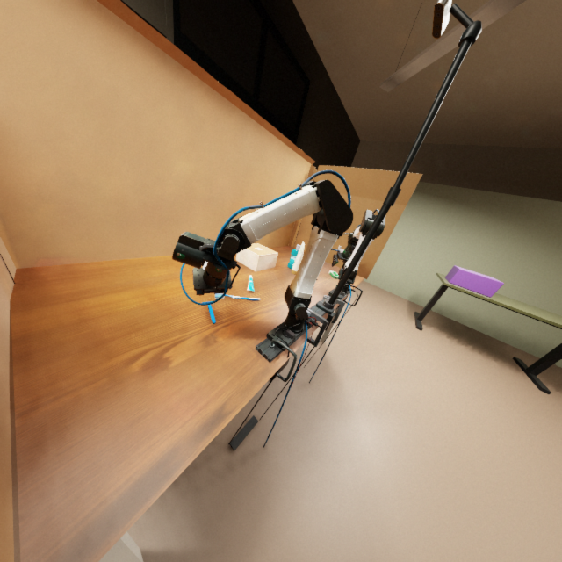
Which one is less deep in the scene, the white box at (252, 259) or the point at (90, 313)?
A. the white box at (252, 259)
B. the point at (90, 313)
Answer:
B.
What's the range from the camera to the point at (114, 514)?
A. 10.8 cm
B. 21.4 cm
Answer:
B.
Relative to the camera, is the point at (457, 504) farther off than the point at (189, 134)?
A. No
B. Yes
Answer:
B.
From this vantage point, how far off is the point at (243, 146)?
A. 178.5 cm
B. 674.1 cm
C. 91.9 cm
D. 346.9 cm
Answer:
C.
Is the point at (87, 434) further back in the scene than the point at (356, 185)?
A. Yes
B. No
Answer:
B.
Say how far the white box at (252, 259) is from the point at (90, 313).
A. 135.1 cm
B. 32.0 cm
C. 65.7 cm
Answer:
C.
